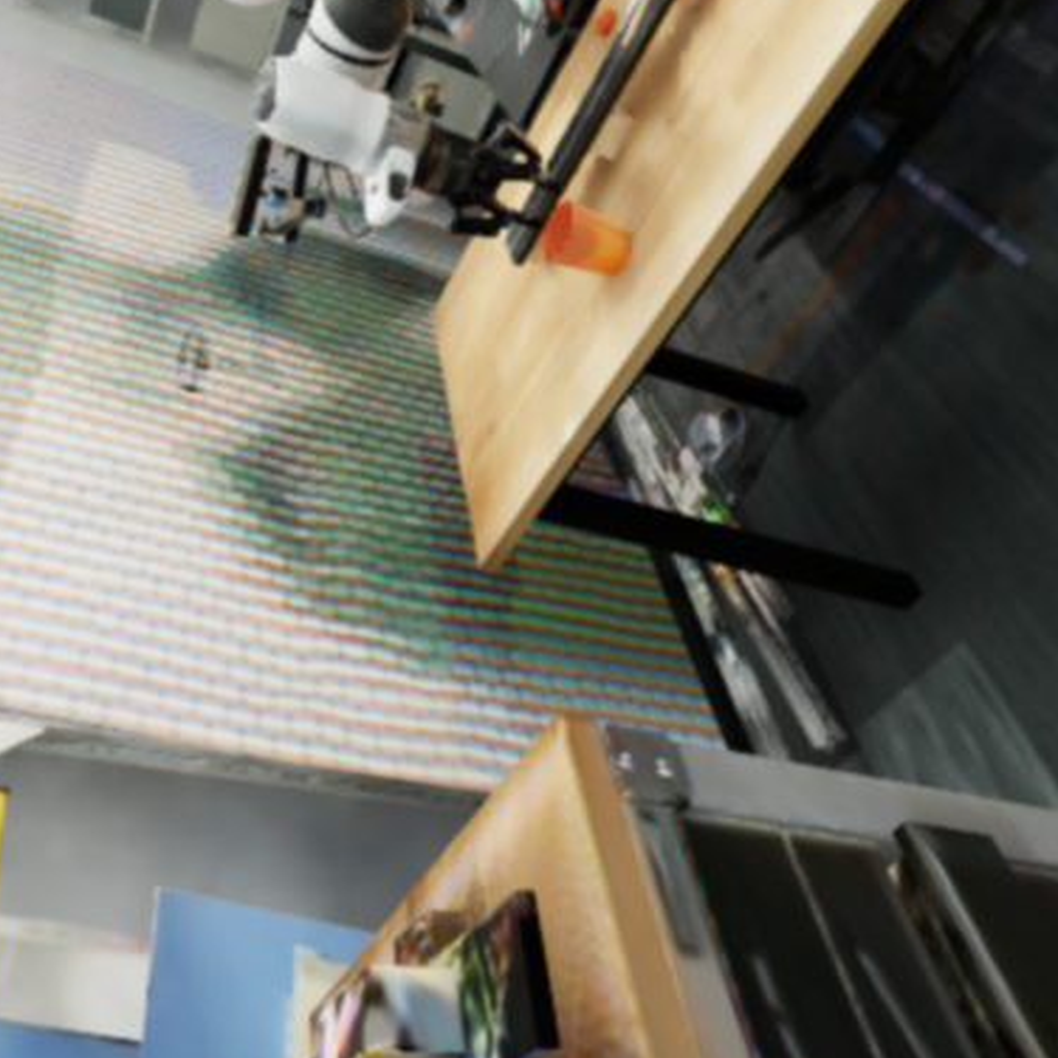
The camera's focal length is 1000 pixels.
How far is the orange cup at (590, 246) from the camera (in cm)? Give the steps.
Actual span ≈ 10.9 cm
Edges: (547, 225), (626, 265)
Apparent span = √((626 - 547)² + (265 - 225)²) = 89 px
Distance from the camera = focal length × actual span / apparent span = 1000 × 10.9 / 89 = 122.5 cm
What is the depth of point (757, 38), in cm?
105.1
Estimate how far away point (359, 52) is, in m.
1.066
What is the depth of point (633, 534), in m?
1.409
